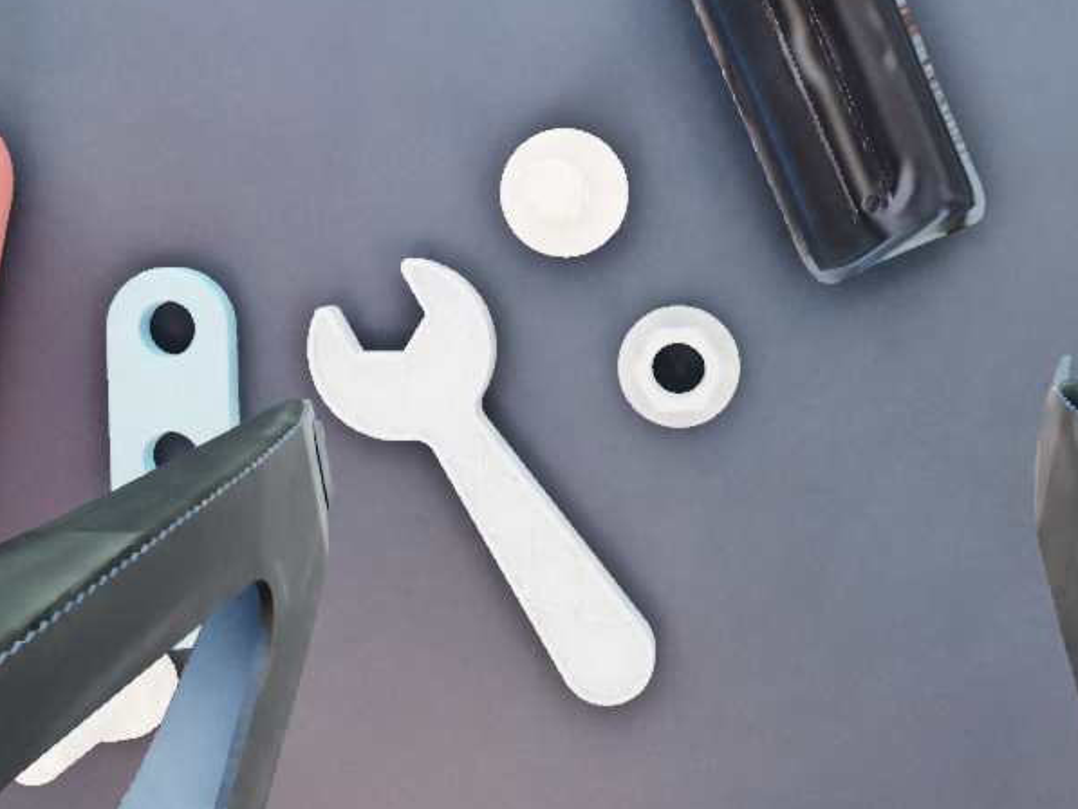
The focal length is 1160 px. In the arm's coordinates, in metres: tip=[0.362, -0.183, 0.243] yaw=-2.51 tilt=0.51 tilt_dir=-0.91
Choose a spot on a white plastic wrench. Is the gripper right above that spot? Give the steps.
White plastic wrench: at (602, 643)
Going straight down, the gripper lands at: (697, 323)
Gap right in the image ≈ -0.025 m
Gap up in the image ≈ -0.086 m
Image right, in the arm's axes = (cos(yaw), sin(yaw)) = (cos(-2.51), sin(-2.51)) = (-0.807, -0.590)
Image up, in the arm's axes = (-sin(yaw), cos(yaw)) = (0.590, -0.807)
Move = gap right × image right + gap up × image up = -0.025 × (-0.807, -0.590) + (-0.086) × (0.590, -0.807) = (-0.031, 0.084) m
New position = tip + move = (0.362, -0.183) + (-0.031, 0.084) = (0.331, -0.099) m
Length of the move = √((-0.031)² + 0.084²) = 0.090 m
Lined up (within 0.02 m)? 0.090 ≥ 0.02, so no
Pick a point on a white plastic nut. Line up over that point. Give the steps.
White plastic nut: at (645, 398)
Going straight down, the gripper lands at: (697, 323)
Gap right in the image ≈ -0.014 m
Gap up in the image ≈ -0.019 m
Image right, in the arm's axes = (cos(yaw), sin(yaw)) = (cos(-2.51), sin(-2.51)) = (-0.807, -0.590)
Image up, in the arm's axes = (-sin(yaw), cos(yaw)) = (0.590, -0.807)
Move = gap right × image right + gap up × image up = -0.014 × (-0.807, -0.590) + (-0.019) × (0.590, -0.807) = (0.000, 0.024) m
New position = tip + move = (0.362, -0.183) + (0.000, 0.024) = (0.362, -0.159) m
Length of the move = √(0.000² + 0.024²) = 0.024 m
Already lined up (within 0.02 m)? 0.024 ≥ 0.02, so no
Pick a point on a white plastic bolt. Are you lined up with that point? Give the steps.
White plastic bolt: at (576, 174)
Going straight down, the gripper lands at: (697, 323)
Gap right in the image ≈ -0.029 m
Gap up in the image ≈ 0.038 m
Image right, in the arm's axes = (cos(yaw), sin(yaw)) = (cos(-2.51), sin(-2.51)) = (-0.807, -0.590)
Image up, in the arm's axes = (-sin(yaw), cos(yaw)) = (0.590, -0.807)
Move = gap right × image right + gap up × image up = -0.029 × (-0.807, -0.590) + 0.038 × (0.590, -0.807) = (0.046, -0.014) m
New position = tip + move = (0.362, -0.183) + (0.046, -0.014) = (0.408, -0.197) m
Length of the move = √(0.046² + (-0.014)²) = 0.048 m
Lined up (within 0.02 m)? 0.048 ≥ 0.02, so no
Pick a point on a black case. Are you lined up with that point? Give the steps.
Black case: at (818, 94)
Going straight down, the gripper lands at: (697, 323)
Gap right in the image ≈ 0.032 m
Gap up in the image ≈ 0.061 m
Image right, in the arm's axes = (cos(yaw), sin(yaw)) = (cos(-2.51), sin(-2.51)) = (-0.807, -0.590)
Image up, in the arm's axes = (-sin(yaw), cos(yaw)) = (0.590, -0.807)
Move = gap right × image right + gap up × image up = 0.032 × (-0.807, -0.590) + 0.061 × (0.590, -0.807) = (0.010, -0.068) m
New position = tip + move = (0.362, -0.183) + (0.010, -0.068) = (0.372, -0.251) m
Length of the move = √(0.010² + (-0.068)²) = 0.069 m
Lined up (within 0.02 m)? 0.069 ≥ 0.02, so no
